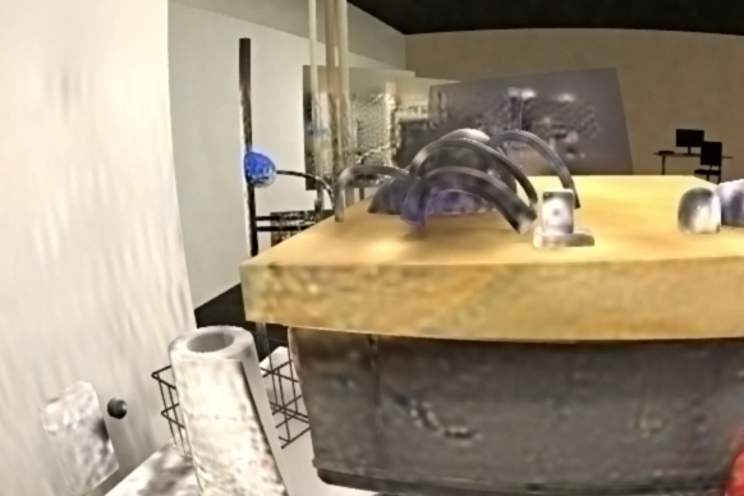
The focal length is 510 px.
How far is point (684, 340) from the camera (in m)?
0.219
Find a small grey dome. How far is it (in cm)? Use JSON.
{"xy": [696, 216], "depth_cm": 23.2}
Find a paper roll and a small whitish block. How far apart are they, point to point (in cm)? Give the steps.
Paper roll: pixel (230, 410), depth ≈ 31.5 cm
Small whitish block: pixel (547, 235), depth ≈ 23.7 cm
Difference across the image ≈ 22.8 cm
Depth difference = 31.5 − 23.7 = 7.8 cm
Distance = √(difference across the image² + depth difference²) = √(22.8² + 7.8²) = 24.1 cm
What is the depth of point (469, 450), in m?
0.258
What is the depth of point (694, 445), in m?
0.229
